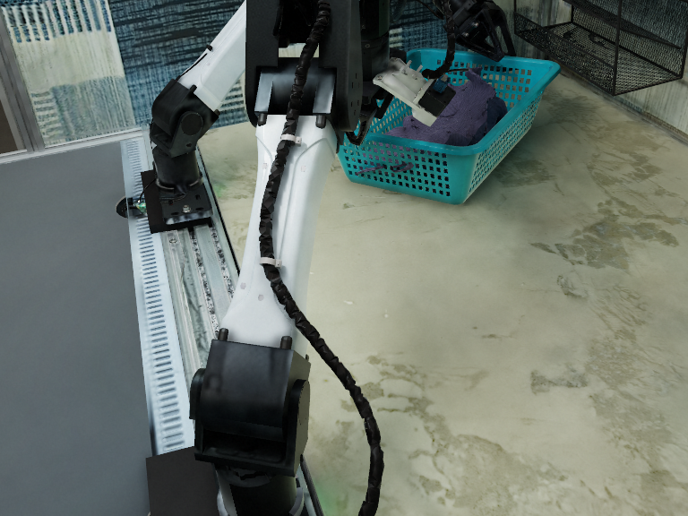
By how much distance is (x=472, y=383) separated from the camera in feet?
2.42

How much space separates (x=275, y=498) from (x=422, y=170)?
56.2cm

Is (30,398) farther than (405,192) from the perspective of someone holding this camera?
No

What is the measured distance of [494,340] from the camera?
78.8 cm

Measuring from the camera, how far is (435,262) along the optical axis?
3.004 feet

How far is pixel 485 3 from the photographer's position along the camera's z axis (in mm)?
1156

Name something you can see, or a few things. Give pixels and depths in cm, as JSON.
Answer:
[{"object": "teal plastic basket", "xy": [465, 174], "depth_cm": 97.9}, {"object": "black wire mesh rack", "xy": [623, 24], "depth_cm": 113.7}]

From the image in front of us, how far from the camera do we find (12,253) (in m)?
1.00

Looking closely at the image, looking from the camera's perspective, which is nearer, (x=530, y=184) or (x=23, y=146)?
(x=530, y=184)

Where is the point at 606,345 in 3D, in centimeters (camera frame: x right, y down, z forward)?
(27.2, 9.1, 77.2)

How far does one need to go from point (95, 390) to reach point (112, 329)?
0.10 metres

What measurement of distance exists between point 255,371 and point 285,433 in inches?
2.03

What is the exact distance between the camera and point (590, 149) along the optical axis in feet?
3.73

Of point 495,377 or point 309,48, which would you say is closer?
point 309,48

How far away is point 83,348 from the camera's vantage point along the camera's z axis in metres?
0.82

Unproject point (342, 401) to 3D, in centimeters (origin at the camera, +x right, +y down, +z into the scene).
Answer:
(-0.2, 14.4, 72.7)

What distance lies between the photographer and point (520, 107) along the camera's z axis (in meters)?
1.02

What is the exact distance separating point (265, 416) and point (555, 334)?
38.7 centimetres
